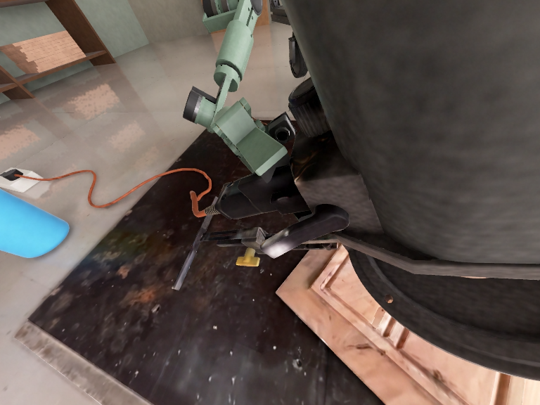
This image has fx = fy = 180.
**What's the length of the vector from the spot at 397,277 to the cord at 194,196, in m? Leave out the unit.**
0.259

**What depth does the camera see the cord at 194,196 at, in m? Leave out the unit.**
0.265

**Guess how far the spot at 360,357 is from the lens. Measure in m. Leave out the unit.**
0.230

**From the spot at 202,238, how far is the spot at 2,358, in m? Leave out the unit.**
0.463

